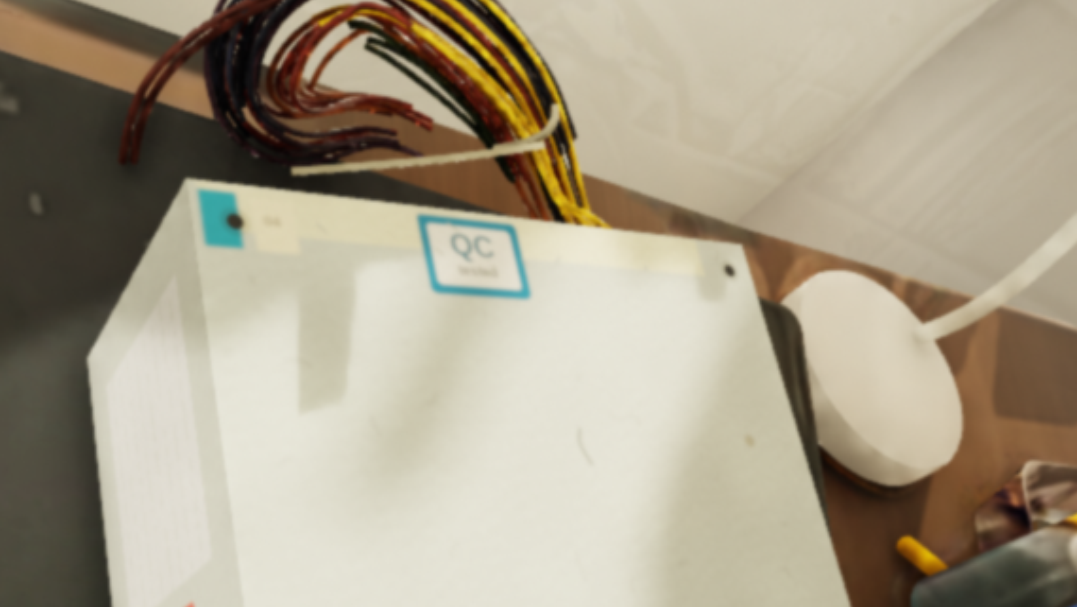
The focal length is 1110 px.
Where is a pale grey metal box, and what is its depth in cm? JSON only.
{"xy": [439, 547], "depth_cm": 22.2}
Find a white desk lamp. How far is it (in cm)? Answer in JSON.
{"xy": [877, 403], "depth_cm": 50.0}
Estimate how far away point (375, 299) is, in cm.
23.6
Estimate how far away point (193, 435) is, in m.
0.22
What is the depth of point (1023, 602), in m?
0.44
